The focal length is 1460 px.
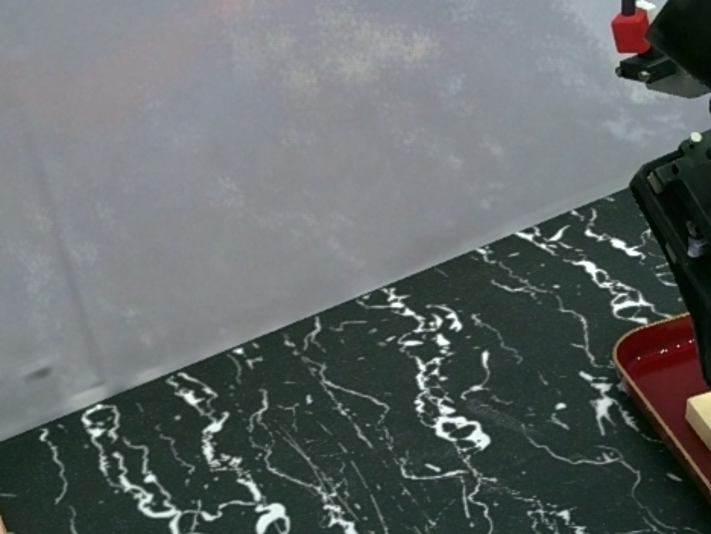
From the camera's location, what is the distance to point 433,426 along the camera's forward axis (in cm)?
89.5

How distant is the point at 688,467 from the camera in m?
0.805

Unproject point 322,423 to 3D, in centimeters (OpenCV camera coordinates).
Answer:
(-2.1, 9.8, 91.7)

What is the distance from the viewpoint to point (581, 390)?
2.956 feet

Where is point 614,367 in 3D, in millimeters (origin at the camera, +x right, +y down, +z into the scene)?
(163, 63, 915)

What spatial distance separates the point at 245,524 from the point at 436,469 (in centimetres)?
11.7

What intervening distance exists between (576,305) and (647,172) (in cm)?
30.6

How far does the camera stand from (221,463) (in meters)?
0.901

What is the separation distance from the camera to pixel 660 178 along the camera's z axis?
0.666 m

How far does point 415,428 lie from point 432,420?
0.012 meters

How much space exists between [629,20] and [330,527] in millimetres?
337

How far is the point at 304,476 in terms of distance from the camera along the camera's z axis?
876 mm

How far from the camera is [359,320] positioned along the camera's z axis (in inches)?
39.69

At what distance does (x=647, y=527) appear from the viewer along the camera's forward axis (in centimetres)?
79.0

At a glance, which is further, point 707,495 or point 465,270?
point 465,270

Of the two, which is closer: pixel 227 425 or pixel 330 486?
pixel 330 486

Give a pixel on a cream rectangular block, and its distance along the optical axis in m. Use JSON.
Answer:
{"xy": [707, 419], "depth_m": 0.830}

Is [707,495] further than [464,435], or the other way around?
[464,435]
